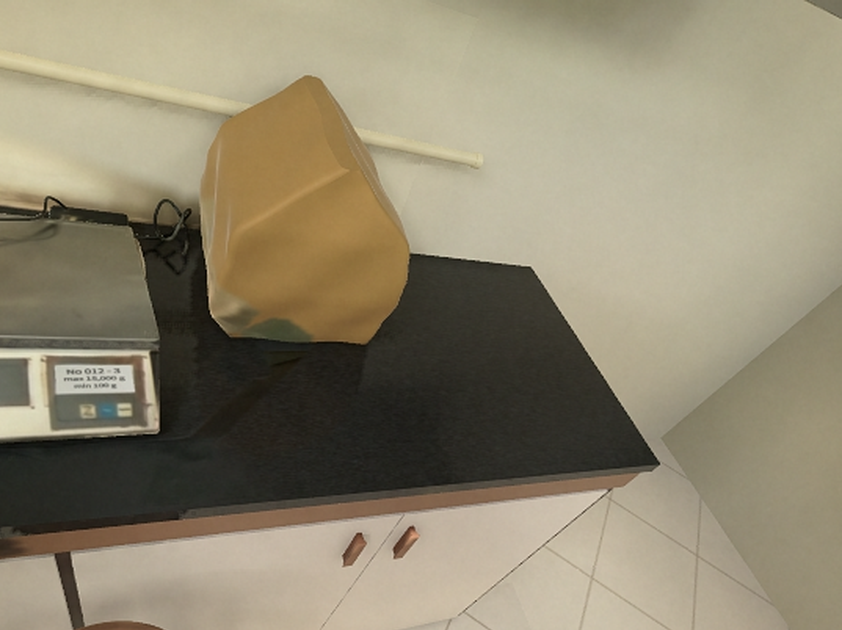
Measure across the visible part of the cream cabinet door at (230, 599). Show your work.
True size ≈ 46.6 cm
Edges: (83, 617), (350, 586)
Size in pixels = √((350 - 83)² + (617 - 586)²) = 269 px
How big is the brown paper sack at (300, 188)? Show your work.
True size ≈ 38.7 cm
Edges: (289, 84), (316, 341)
Size in pixels = √((316 - 289)² + (341 - 84)²) = 258 px
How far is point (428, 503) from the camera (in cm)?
88.0
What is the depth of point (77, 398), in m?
0.651
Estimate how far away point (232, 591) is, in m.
0.931
